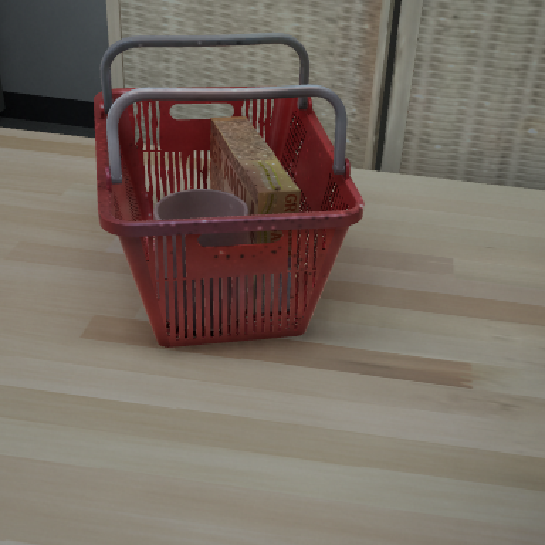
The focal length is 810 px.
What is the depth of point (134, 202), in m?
0.782
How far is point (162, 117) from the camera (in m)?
0.803
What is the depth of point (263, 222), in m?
0.588
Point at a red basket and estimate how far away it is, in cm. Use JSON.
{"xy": [115, 215], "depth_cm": 60.6}
